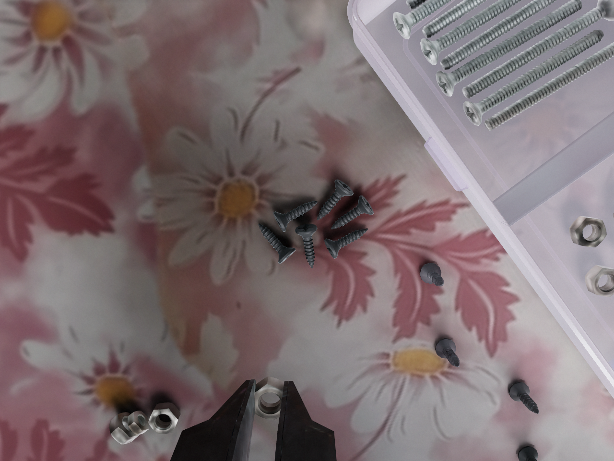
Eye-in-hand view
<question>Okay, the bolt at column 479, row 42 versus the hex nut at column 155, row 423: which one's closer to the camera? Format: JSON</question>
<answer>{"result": "bolt"}</answer>
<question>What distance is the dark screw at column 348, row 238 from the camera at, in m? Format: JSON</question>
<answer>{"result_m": 0.176}</answer>
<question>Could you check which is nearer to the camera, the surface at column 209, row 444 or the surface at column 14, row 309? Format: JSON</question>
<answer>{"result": "surface at column 209, row 444"}</answer>
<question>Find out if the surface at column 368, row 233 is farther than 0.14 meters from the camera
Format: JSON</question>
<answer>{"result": true}</answer>
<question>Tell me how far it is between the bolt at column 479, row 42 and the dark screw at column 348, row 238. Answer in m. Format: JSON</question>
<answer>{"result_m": 0.079}</answer>
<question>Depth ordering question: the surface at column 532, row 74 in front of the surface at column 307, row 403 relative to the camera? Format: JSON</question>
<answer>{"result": true}</answer>
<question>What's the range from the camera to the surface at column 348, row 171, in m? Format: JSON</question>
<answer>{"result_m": 0.176}</answer>
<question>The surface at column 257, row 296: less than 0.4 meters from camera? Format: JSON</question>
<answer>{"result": true}</answer>
